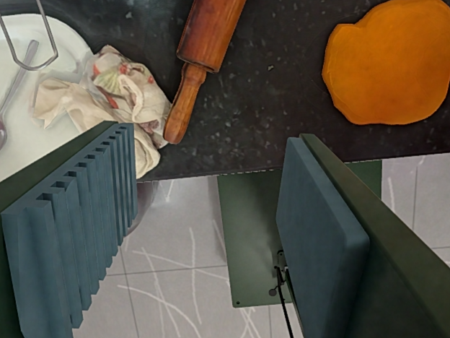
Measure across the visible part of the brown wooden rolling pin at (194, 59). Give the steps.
True span ≈ 5.1 cm
Opposite edges: (176, 52), (219, 69)
Apparent span = √((219 - 176)² + (69 - 52)²) = 46 px
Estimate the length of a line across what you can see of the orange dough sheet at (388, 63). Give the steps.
True span ≈ 14.1 cm
Opposite edges: (388, 1), (388, 124)
Apparent span = 124 - 1 = 123 px
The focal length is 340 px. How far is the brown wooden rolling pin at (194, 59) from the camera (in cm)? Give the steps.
Distance from the camera = focal length × true span / apparent span = 340 × 5.1 / 46 = 37.7 cm
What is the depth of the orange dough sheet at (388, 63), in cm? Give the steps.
Distance from the camera = focal length × true span / apparent span = 340 × 14.1 / 123 = 39.0 cm
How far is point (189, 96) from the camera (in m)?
0.41
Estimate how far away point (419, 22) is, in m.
0.41
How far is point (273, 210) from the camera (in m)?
1.11
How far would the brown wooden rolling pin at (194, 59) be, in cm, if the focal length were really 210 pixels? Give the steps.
Distance from the camera = focal length × true span / apparent span = 210 × 5.1 / 46 = 23.3 cm
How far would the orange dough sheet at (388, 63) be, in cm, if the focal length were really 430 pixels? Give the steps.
Distance from the camera = focal length × true span / apparent span = 430 × 14.1 / 123 = 49.3 cm
